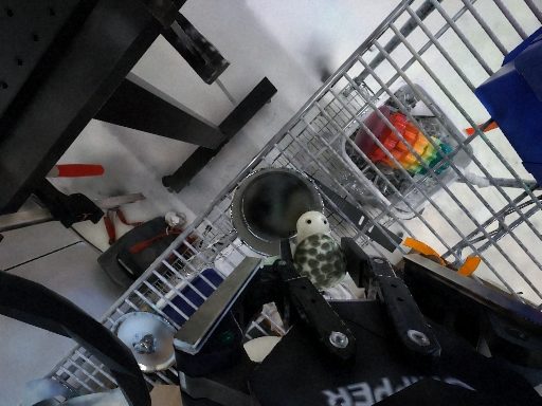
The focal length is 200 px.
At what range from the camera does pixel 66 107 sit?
184 mm

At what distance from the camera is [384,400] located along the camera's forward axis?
1.41 inches

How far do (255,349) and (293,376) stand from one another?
0.223 m

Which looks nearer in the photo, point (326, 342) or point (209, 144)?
point (326, 342)

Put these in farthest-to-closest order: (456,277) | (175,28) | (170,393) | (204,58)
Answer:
(170,393)
(204,58)
(175,28)
(456,277)

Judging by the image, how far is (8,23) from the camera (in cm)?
16.3

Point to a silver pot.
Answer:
[269, 209]

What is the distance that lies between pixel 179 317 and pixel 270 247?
0.685 metres

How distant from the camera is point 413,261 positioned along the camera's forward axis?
110 mm

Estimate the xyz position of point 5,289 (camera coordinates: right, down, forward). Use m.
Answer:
(-0.046, 0.015, 0.035)

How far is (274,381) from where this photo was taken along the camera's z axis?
60mm

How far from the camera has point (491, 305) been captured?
0.262ft

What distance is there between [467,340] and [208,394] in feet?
0.365

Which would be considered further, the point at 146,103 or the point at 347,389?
the point at 146,103

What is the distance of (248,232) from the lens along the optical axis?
232 millimetres

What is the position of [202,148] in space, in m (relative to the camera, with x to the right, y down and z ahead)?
(-0.293, -0.234, 0.848)

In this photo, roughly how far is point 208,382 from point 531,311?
0.395 ft

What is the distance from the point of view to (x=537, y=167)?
197 mm
